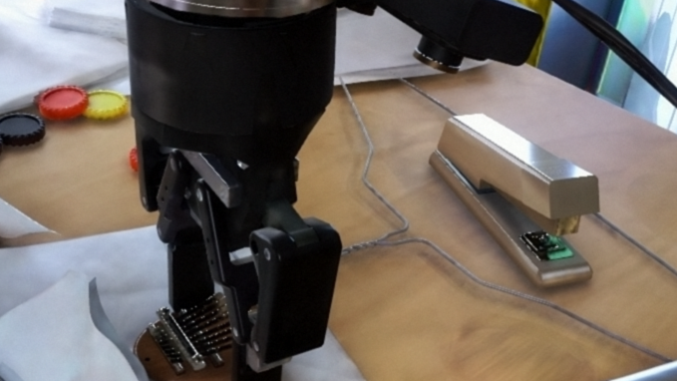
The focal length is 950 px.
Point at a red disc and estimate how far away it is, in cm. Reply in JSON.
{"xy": [74, 104], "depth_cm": 62.4}
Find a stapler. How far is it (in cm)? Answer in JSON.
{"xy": [534, 207], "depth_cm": 52.6}
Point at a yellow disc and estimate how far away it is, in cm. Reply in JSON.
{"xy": [111, 100], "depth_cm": 64.1}
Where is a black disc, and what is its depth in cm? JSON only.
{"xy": [10, 133], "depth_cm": 59.2}
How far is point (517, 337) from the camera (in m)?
0.50
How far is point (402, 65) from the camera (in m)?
0.73
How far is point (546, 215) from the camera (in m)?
0.52
